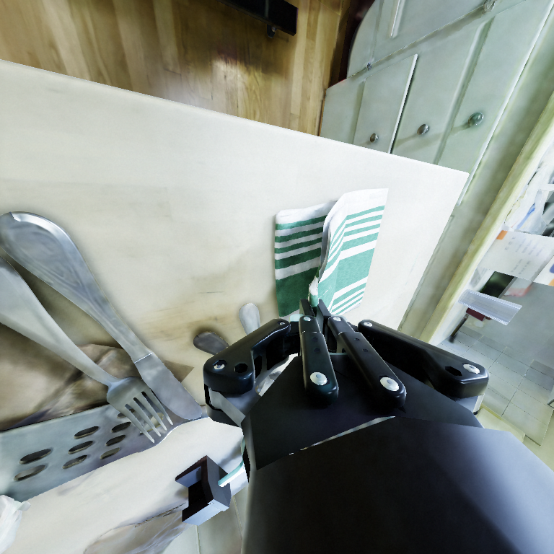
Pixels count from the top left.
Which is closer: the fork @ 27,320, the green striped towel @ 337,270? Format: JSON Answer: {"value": "fork"}
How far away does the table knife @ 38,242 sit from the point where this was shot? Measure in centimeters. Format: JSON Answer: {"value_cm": 10.0}
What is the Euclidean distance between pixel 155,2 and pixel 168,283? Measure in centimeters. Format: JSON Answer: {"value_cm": 107.0}
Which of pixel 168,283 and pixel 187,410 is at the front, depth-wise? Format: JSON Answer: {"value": "pixel 168,283"}
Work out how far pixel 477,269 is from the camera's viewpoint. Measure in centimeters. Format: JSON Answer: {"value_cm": 67.3}
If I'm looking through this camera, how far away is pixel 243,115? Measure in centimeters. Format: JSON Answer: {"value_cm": 85.4}
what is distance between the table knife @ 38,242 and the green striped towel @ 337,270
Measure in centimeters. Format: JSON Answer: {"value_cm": 24.1}
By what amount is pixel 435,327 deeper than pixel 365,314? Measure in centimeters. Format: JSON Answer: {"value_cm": 37.8}
